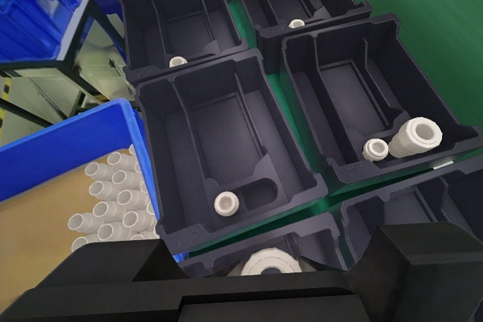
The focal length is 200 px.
Operator: Aligning with the small fitting at <376, 145>. Lateral correction? Vertical correction? Roughly is fine. Answer in a sentence.
Robot: For the TCP to aim directly at the small fitting at <376, 145>, the required in-plane correction is 0.16m to the right and 0.04m up.
Operator: Estimate how far the black plastic tray at <208, 141> sits to the left or right of the gripper tips. Roughly is fine. Answer in a sentence.
Robot: The lateral move that lines the hand up with the black plastic tray at <208, 141> is 0.10m to the left.
Operator: With 0.5m more along my pointing direction, would I still be short of the black plastic tray at <208, 141>? Reply YES or NO.
Robot: NO
Operator: How far should I advance the hand so its fingertips are level with the white fitting at <413, 139>? Roughly is fine. Answer in a sentence.
Robot: Only counting the approach direction, the white fitting at <413, 139> is forward of the fingertip plane by 0.13m.
Operator: If I wanted my jaws lined up with the white fitting at <413, 139>, how far would I slide sideways? Roughly is fine. Answer in a sentence.
Robot: Taken left-right from the claw, the white fitting at <413, 139> is located 0.19m to the right.
Operator: gripper pushed 0.31m where it points... still short of the small fitting at <376, 145>? Reply YES or NO.
Robot: NO
Operator: which way in the cam pic up or down so the jaws face the black plastic tray at <208, 141>
Answer in a sentence.
Robot: Judging by the wrist camera, the tool tip reaches alignment with the black plastic tray at <208, 141> by moving up.
Operator: Tell me the up/down offset of the white fitting at <413, 139> relative to the end effector's line of sight in the wrist image. Roughly is fine. Answer in a sentence.
Robot: To line the gripper up with the white fitting at <413, 139> in its own frame, it must move 0.06m up.
